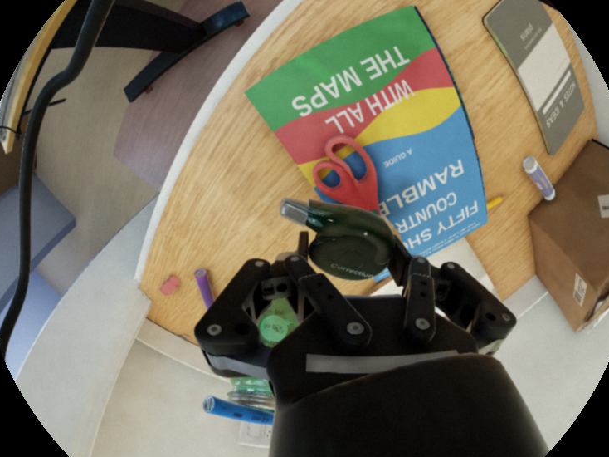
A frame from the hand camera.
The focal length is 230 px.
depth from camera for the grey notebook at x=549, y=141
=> Somewhere near 16cm.
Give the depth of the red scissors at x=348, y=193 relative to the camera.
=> Close to 18cm.
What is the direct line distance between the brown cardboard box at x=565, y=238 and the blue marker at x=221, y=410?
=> It's about 44cm.
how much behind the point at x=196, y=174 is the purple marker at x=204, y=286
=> 7cm farther.
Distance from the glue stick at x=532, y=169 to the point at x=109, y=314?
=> Around 66cm.
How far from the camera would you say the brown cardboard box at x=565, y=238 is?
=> About 16cm from the camera.
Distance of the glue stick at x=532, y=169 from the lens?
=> Its depth is about 17cm.
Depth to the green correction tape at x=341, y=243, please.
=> Depth: 14cm.
